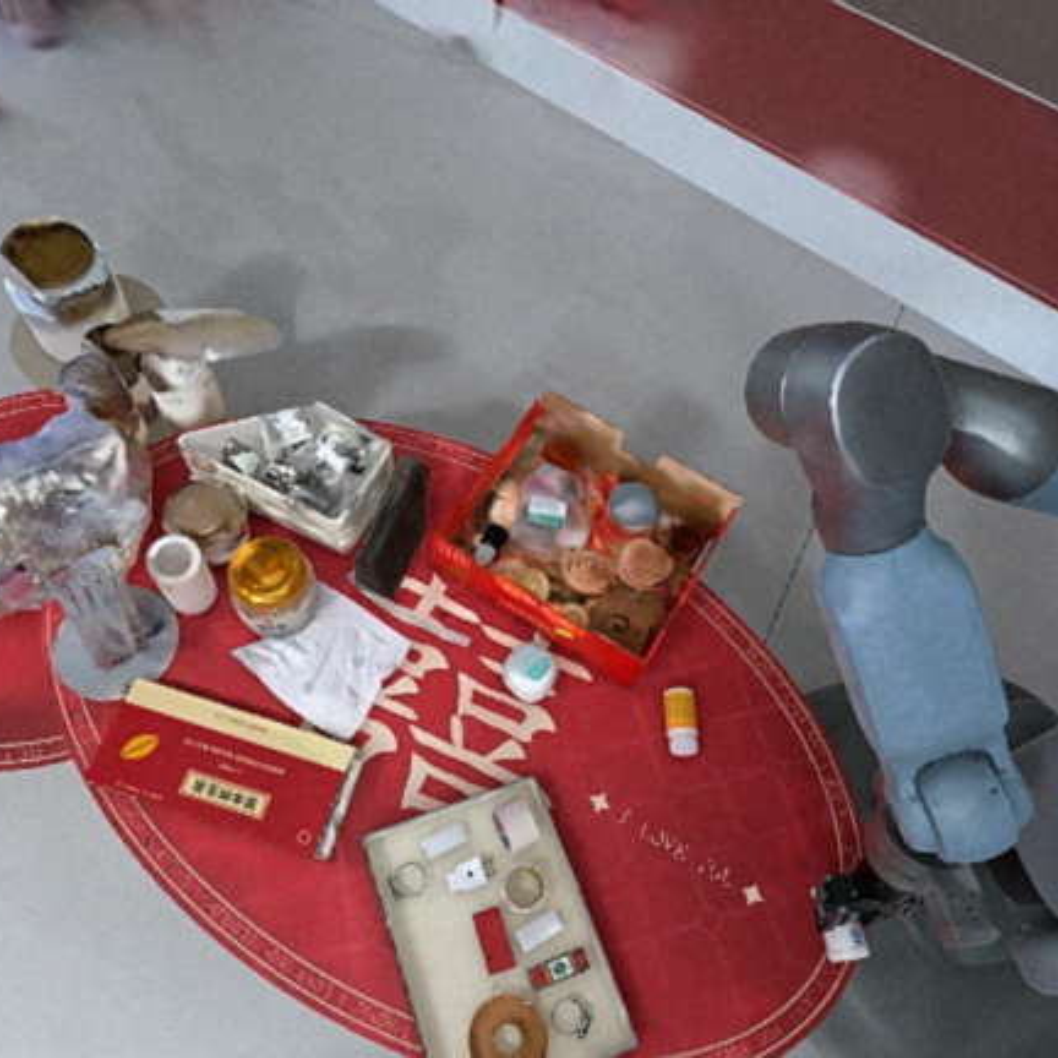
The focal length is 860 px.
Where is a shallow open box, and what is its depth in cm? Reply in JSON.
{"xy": [437, 990], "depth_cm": 92.2}
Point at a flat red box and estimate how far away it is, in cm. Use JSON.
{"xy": [280, 789], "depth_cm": 98.8}
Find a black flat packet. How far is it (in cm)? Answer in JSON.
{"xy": [385, 552], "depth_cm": 108.0}
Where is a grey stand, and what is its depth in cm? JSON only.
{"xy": [135, 633], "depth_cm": 97.8}
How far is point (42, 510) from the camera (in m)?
1.068
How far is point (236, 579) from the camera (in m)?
1.034
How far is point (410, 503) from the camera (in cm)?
112.3
